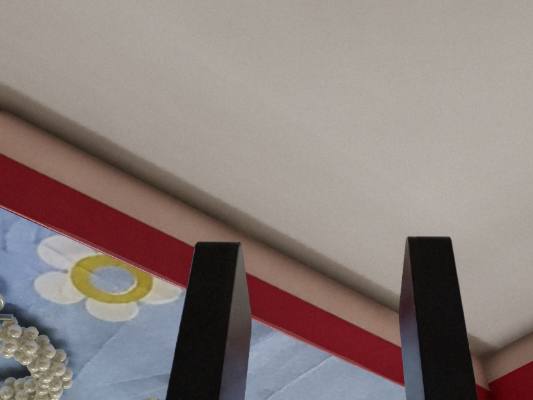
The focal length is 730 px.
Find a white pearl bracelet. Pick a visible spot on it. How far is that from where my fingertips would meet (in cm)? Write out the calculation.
Where the fingertips would meet: at (323, 285), depth ≈ 11.7 cm
White pearl bracelet: at (47, 386), depth ≈ 26.0 cm
Forward = object depth - fingertip depth = 26.0 - 11.7 = 14.3 cm
Right of the fingertips ≈ -9.9 cm
Down from the fingertips ≈ 5.4 cm
Total distance = √(forward² + right² + down²) = √(14.3² + (-9.9)² + 5.4²) = 18.2 cm
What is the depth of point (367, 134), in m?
0.193
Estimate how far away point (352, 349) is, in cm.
22.7
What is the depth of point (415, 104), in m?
0.186
